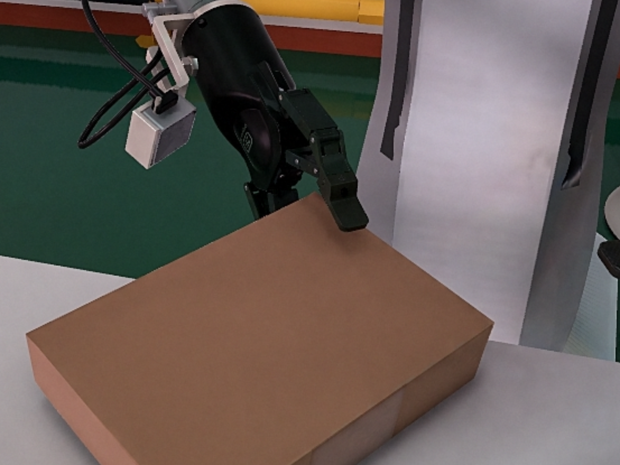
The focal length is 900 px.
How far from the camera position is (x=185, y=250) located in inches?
72.82

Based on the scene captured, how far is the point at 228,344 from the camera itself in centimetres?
55.4

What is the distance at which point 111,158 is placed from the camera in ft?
6.983

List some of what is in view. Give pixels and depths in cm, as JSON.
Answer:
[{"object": "small brown cardboard box", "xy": [192, 346], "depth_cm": 55.0}]

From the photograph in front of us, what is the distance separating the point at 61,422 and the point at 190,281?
0.123 m

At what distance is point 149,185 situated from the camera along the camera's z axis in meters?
2.040

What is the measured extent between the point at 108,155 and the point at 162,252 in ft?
1.364

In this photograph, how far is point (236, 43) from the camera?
706mm

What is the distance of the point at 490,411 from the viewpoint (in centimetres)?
59.6

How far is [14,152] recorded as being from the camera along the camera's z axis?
2.138 m

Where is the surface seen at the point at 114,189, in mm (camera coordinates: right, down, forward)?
(-441, -96, 2022)

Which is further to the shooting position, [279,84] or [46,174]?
[46,174]

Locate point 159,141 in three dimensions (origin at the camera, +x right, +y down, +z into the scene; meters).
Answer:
(-0.111, -0.067, 0.660)

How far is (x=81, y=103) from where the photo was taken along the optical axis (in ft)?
7.683

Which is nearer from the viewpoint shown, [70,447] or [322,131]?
[70,447]

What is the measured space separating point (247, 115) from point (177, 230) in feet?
4.064

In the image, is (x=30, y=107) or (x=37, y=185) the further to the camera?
(x=30, y=107)

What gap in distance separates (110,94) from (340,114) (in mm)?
618
